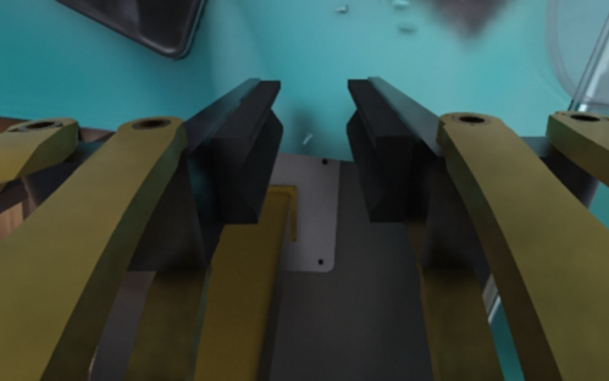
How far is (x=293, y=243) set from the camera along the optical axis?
1109mm

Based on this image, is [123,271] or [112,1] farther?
[112,1]

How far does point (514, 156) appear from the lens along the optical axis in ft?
0.13

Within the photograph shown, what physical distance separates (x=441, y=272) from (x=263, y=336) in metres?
0.54

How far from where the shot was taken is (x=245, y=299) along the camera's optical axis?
60.8 cm

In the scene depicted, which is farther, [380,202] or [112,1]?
[112,1]

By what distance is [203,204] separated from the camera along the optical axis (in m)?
0.06

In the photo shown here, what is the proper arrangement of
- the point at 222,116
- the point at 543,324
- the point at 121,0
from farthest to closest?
the point at 121,0, the point at 222,116, the point at 543,324

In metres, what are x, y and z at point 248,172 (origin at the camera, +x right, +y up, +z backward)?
(-0.013, 0.004, -0.081)

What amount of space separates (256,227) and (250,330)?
31.5 cm

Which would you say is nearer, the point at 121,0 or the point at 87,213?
the point at 87,213

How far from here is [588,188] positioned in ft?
0.18

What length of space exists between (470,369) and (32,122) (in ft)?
0.26

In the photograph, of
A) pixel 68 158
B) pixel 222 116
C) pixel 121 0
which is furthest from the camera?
pixel 121 0

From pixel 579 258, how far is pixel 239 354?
55.0cm

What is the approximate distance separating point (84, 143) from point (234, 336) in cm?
53.3

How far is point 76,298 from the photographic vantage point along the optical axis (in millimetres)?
21

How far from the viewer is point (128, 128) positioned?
0.178 ft

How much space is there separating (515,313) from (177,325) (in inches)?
1.88

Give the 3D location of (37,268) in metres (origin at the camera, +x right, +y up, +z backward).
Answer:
(-0.019, -0.005, -0.024)

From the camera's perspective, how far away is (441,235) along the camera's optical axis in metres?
0.06

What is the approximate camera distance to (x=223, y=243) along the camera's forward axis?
0.77 m

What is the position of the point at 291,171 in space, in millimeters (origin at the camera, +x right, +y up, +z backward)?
(-38, 56, -1002)
